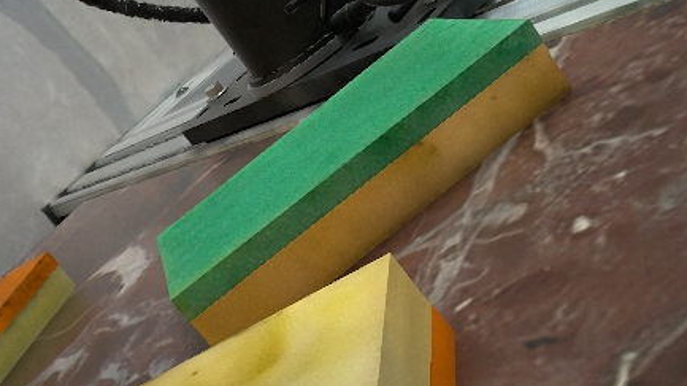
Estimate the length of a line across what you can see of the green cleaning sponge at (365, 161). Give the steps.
Real size ≈ 11.4 cm
Edges: (179, 311), (534, 27)
Size in pixels = √((534 - 179)² + (311 - 27)²) = 455 px
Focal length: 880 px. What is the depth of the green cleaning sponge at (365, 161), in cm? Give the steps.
Depth = focal length × real size / size in pixels = 880 × 11.4 / 455 = 22.0 cm
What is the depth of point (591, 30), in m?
0.254
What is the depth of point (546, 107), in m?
0.226
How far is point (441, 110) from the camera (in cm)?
22.1
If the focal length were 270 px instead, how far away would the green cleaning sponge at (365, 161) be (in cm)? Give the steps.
Depth = focal length × real size / size in pixels = 270 × 11.4 / 455 = 6.8 cm
